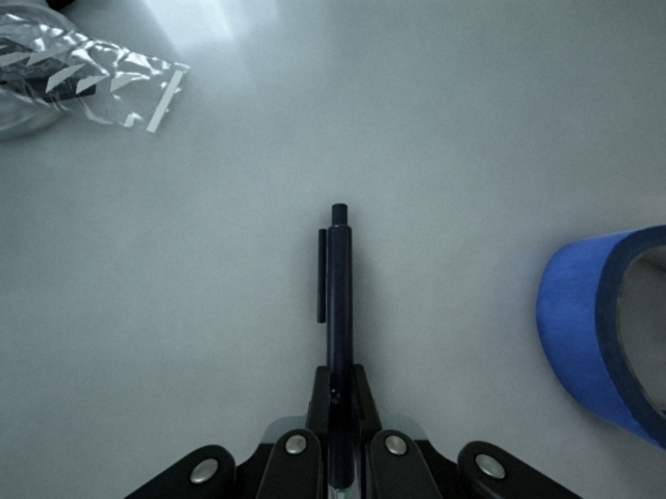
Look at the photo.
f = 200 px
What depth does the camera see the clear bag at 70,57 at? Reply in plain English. Roughly 11.3 cm.
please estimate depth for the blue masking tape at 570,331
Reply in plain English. Maybe 8.8 cm.
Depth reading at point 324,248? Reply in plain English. 9.6 cm from the camera.
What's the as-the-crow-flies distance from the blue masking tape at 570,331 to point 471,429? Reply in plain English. Straight line: 6.4 cm.
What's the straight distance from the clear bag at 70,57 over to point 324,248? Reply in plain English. It's about 18.1 cm.
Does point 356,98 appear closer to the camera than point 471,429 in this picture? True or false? false
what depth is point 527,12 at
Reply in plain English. Depth: 13.8 cm.
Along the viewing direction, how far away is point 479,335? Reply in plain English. 10.4 cm.
